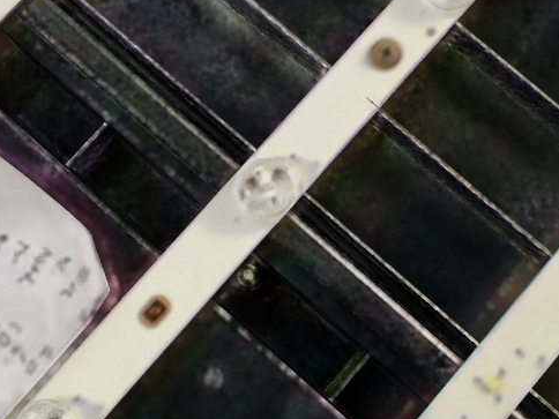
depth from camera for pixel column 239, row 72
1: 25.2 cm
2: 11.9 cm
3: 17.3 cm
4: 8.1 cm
3

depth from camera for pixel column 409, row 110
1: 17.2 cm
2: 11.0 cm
1

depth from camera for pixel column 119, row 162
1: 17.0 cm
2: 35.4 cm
1

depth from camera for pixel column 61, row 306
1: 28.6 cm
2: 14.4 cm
2

